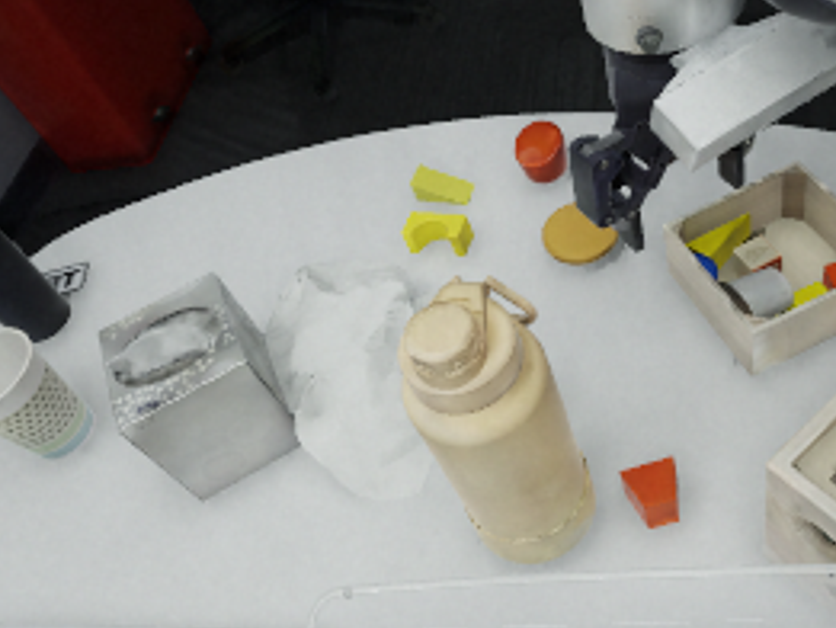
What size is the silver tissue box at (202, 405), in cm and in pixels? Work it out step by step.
Actual size ≈ 16.7 cm
Endpoints: (150, 304), (242, 480)
Size in the image = √((242 − 150)² + (480 − 304)²) = 199 px
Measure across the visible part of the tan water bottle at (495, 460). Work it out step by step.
Actual size ≈ 8.4 cm
Endpoints: (451, 483), (570, 421)
Size in the image = √((570 − 451)² + (483 − 421)²) = 134 px
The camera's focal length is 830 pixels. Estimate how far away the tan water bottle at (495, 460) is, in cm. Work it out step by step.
Depth = focal length × actual size ÷ size in the image = 830 × 8.4 ÷ 134 = 52.0 cm
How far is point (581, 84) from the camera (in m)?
2.023
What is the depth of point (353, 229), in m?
0.878
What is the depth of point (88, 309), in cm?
89.9
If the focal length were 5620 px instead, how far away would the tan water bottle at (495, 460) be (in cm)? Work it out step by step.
Depth = focal length × actual size ÷ size in the image = 5620 × 8.4 ÷ 134 = 352.3 cm
